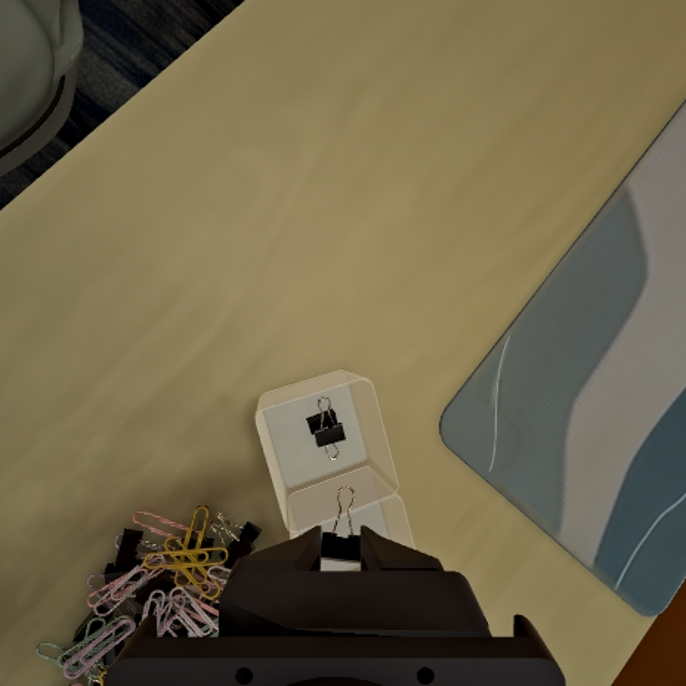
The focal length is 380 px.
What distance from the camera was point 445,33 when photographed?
0.279m

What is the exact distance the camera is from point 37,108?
48.7 cm

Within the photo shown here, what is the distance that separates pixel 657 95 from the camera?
326 mm

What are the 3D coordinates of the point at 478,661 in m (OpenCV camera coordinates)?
(0.030, 0.070, 0.086)

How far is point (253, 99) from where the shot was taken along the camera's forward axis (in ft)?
0.826

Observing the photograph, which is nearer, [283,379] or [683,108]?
[283,379]

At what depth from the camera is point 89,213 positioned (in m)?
0.234

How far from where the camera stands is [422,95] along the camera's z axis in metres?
0.278

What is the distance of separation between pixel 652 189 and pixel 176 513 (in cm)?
45.9

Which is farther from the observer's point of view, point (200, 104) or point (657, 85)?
point (657, 85)

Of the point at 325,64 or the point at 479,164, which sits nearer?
the point at 325,64

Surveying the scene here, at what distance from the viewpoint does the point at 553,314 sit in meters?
0.311

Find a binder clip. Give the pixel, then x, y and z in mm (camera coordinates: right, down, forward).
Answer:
[340,547], at (-1, 99, 187)

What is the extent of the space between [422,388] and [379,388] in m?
0.034

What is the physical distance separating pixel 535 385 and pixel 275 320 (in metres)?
0.215

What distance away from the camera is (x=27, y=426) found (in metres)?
0.234

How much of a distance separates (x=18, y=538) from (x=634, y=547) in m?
0.474

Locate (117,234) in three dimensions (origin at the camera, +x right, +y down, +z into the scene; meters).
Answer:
(-0.141, -0.069, 0.238)
